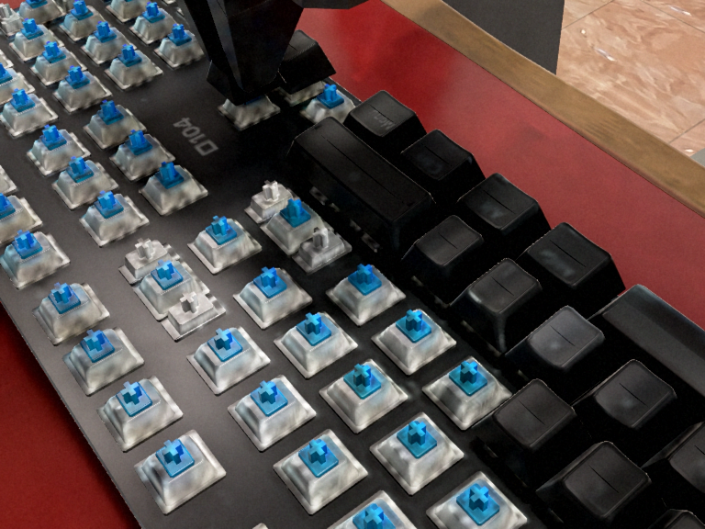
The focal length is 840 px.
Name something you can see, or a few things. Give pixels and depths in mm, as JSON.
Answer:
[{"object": "wide black keycap", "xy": [374, 177], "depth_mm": 223}]

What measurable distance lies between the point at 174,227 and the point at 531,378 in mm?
108

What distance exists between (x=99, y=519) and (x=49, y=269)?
0.068m

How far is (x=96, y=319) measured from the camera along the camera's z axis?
214mm

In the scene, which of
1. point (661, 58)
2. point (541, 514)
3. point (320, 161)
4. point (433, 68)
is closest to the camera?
point (541, 514)

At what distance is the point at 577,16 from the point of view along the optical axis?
5.621ft

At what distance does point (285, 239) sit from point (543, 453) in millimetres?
92

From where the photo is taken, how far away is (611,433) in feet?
0.571

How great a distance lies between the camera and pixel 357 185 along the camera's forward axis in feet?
0.729

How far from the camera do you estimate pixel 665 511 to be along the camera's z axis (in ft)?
0.566

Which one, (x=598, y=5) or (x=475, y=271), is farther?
(x=598, y=5)

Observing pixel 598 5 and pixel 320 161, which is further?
pixel 598 5

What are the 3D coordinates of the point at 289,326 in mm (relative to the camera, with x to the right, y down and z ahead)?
(-16, 15, 211)

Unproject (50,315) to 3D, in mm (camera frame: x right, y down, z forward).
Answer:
(-75, 13, 210)

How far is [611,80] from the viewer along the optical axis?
1571 mm

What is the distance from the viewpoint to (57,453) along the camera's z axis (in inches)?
8.31

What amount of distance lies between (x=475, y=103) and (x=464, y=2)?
0.669 feet

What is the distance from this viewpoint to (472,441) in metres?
0.187
